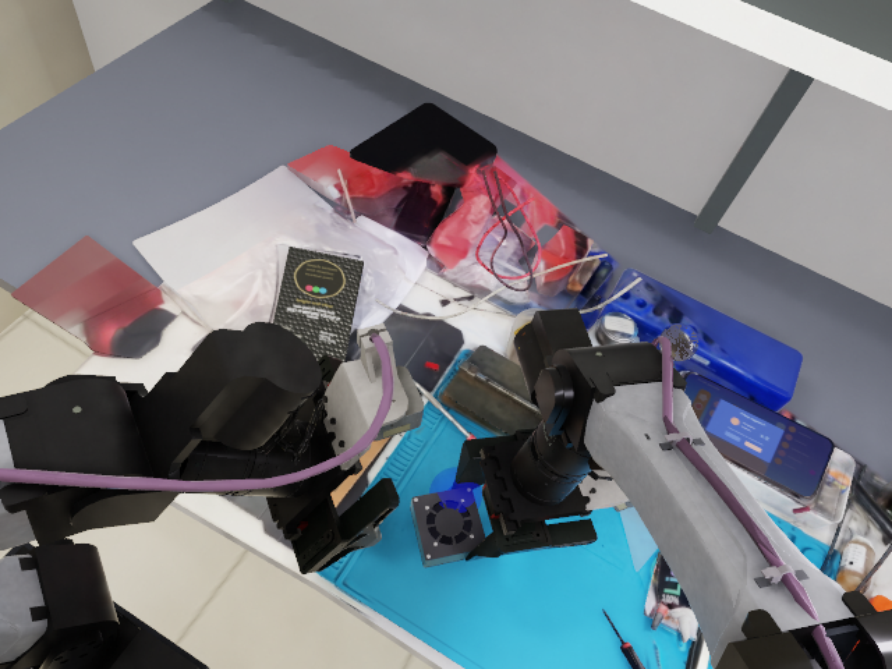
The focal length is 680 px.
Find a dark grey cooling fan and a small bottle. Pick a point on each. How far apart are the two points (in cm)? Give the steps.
Dark grey cooling fan: pixel (445, 509), depth ≈ 66.5 cm
Small bottle: pixel (855, 554), depth ≈ 75.9 cm
Gap in the image plane ≈ 46.0 cm
Depth gap = 75.9 − 66.5 = 9.4 cm
Distance = √(gap in the image plane² + depth gap²) = √(46.0² + 9.4²) = 47.0 cm
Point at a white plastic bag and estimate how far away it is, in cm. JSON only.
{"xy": [220, 247], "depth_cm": 86.7}
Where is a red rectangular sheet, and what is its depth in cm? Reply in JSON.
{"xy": [66, 286], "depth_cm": 83.8}
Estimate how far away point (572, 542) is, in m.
0.611
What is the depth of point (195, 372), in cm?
39.6
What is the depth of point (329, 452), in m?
0.494
